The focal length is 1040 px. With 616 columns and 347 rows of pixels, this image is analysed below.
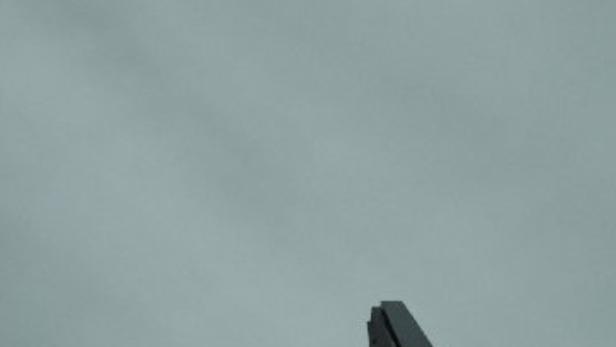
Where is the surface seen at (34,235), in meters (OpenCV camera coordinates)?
(-0.125, 0.029, 0.468)

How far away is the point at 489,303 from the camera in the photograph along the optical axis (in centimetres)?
50.8

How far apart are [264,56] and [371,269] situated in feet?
0.368

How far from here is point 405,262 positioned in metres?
0.497

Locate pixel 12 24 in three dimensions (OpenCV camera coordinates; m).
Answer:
(-0.130, -0.065, 0.445)

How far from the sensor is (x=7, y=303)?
0.474 meters

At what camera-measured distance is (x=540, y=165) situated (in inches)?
19.50

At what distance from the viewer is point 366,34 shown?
18.48 inches

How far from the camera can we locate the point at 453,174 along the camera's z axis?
490 millimetres

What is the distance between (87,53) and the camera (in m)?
0.453

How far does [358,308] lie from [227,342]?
0.208 feet

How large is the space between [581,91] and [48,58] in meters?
0.241

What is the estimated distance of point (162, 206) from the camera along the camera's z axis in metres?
0.474

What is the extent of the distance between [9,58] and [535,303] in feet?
0.885

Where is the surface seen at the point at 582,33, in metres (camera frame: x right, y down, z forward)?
(0.123, -0.064, 0.484)

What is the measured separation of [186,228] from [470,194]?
132 mm

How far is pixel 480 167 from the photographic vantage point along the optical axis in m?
0.492

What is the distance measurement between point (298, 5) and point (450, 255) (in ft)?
0.451
